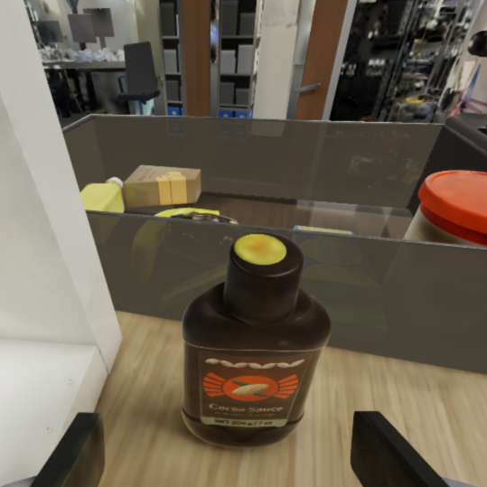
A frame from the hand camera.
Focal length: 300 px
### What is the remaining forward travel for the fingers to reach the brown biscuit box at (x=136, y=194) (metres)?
0.353

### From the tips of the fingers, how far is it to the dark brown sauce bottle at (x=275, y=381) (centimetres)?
4.9

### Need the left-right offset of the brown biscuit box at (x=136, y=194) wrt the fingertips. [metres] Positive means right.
-0.105

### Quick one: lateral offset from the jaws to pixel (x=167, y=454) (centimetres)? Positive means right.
-3.2

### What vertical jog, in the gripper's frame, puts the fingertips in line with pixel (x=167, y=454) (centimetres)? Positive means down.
8.2

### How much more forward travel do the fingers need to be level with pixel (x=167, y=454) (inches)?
3.2

